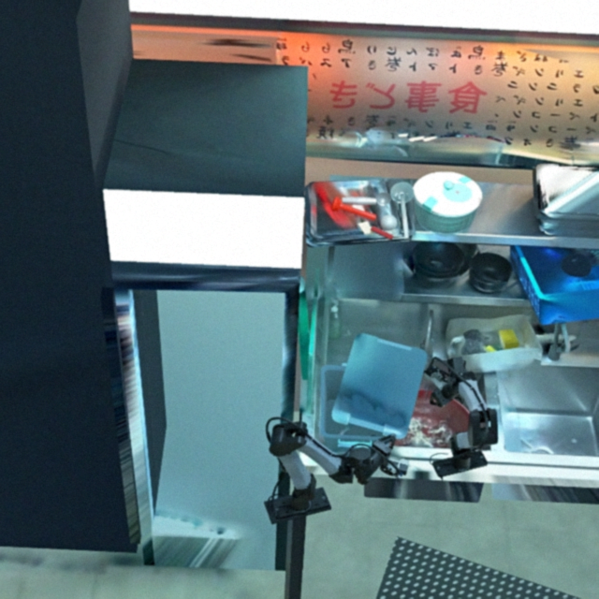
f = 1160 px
**The point at (399, 370) is how far from the black round pans at (498, 270)? Roughly is fine. Answer in a sentence.**
It comes to 0.6 m.

**Check whether the distance from the camera to the black pan at (442, 259) is below 2 m. Return a boolean.**
false

**The point at (324, 211): more than 2 m from the lens or not? Return a boolean.**
true

**Depth reading at the black round pans at (498, 270)? Roughly is fine. Tell me briefly.**
Maybe 4.4 m.

**What depth does the camera see the point at (408, 361) at? Roughly is fine. Answer in a sentence.**
It's roughly 4.2 m from the lens.

**Does the point at (399, 370) or the point at (456, 568) sit farther from the camera? Answer in a sentence.**
I think the point at (456, 568).

